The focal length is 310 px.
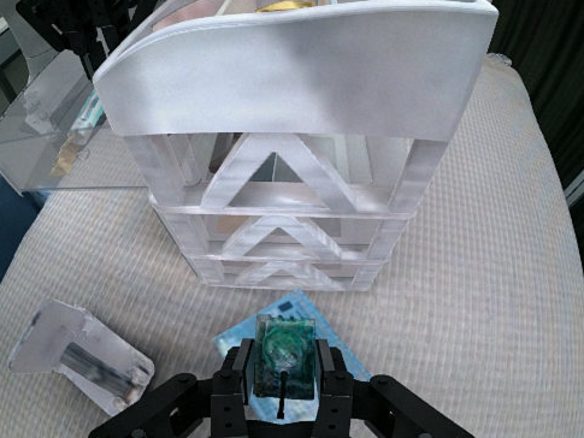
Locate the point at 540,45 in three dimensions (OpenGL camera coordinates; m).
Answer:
(0.626, 0.437, -0.521)

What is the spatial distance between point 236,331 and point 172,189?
0.331ft

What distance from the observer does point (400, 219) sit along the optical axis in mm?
170

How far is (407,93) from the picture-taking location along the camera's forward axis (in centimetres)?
9.9

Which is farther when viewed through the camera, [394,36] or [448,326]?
[448,326]

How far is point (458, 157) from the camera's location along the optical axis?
36.6cm

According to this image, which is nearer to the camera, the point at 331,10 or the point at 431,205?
the point at 331,10

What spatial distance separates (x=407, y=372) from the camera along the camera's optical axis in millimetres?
231

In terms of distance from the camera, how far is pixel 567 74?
1.577ft

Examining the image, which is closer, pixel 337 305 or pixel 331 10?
pixel 331 10

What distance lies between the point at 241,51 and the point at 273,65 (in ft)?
0.039

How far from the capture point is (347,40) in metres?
0.085

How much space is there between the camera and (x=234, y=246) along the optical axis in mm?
202

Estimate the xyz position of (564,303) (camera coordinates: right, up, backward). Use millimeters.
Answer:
(311, -98, -251)

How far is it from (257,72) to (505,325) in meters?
0.310

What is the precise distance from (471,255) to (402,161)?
0.578 ft

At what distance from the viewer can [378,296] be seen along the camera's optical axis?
0.269m

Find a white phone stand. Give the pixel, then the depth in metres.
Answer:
(99, 349), 0.228 metres
